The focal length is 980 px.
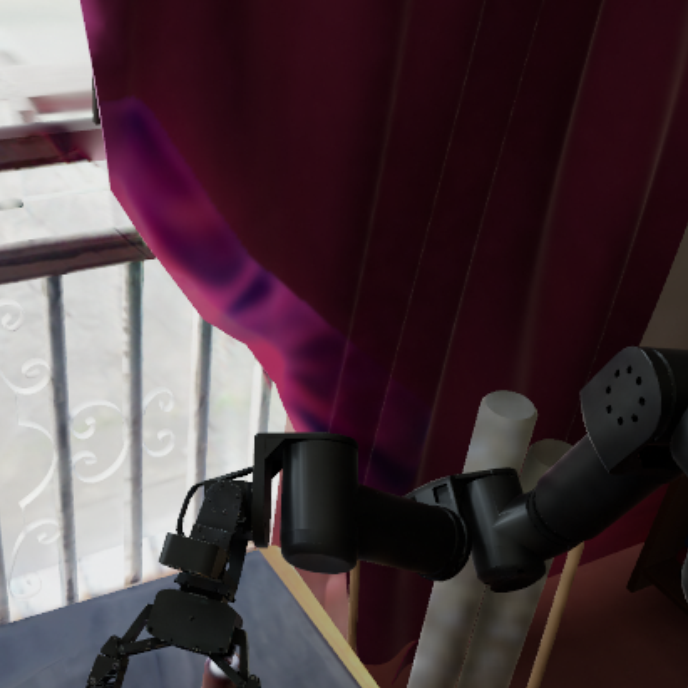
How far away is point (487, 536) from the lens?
107.7 centimetres

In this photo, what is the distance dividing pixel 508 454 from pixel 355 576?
42.9 cm

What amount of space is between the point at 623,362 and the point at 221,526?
1.286ft

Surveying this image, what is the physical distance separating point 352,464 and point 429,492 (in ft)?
0.606

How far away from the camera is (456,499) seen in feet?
3.560

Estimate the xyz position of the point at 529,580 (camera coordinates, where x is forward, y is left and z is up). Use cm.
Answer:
(108.3, -20.5, -26.1)

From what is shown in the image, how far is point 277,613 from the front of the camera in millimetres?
1255

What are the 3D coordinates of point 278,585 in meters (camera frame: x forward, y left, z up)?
(1.299, 0.087, -0.323)

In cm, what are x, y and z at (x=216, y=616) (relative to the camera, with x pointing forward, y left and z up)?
(89.4, 11.8, -25.3)

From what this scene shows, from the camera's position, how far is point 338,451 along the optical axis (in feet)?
3.119

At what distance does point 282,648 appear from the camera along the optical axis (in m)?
1.207

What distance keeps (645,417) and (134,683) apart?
66.9 centimetres

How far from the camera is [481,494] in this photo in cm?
110.1

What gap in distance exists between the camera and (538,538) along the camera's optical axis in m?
1.061

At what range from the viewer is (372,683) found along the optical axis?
1.182 metres

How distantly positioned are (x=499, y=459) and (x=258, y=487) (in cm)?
70.0

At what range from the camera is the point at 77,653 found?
1157mm
